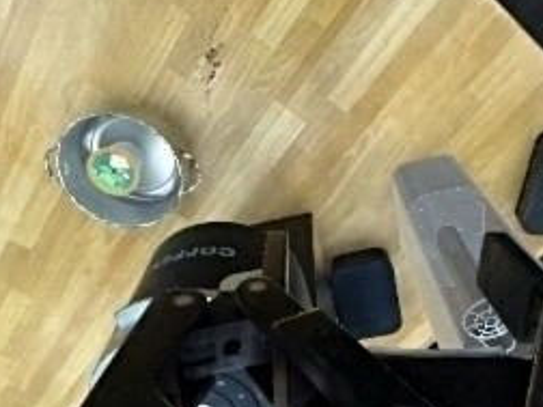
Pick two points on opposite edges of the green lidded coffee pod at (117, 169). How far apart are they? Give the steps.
Actual size ≈ 5.4 cm
Edge pixels: (86, 169), (140, 169)
Size in the image = 140 − 86 = 54 px
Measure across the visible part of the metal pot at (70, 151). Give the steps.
Actual size ≈ 12.8 cm
Edge pixels: (80, 208), (168, 120)
Size in the image = √((168 − 80)² + (208 − 120)²) = 124 px
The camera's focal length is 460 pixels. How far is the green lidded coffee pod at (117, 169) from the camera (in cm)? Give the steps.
Distance from the camera = focal length × actual size ÷ size in the image = 460 × 5.4 ÷ 54 = 46.0 cm
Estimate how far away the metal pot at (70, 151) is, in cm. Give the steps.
Distance from the camera = focal length × actual size ÷ size in the image = 460 × 12.8 ÷ 124 = 47.5 cm
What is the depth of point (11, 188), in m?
0.516
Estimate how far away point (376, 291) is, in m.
0.556
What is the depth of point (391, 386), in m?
0.080
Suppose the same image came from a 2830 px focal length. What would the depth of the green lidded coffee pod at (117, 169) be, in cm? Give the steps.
Distance from the camera = focal length × actual size ÷ size in the image = 2830 × 5.4 ÷ 54 = 283.0 cm
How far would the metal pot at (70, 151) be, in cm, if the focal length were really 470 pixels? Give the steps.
Distance from the camera = focal length × actual size ÷ size in the image = 470 × 12.8 ÷ 124 = 48.5 cm
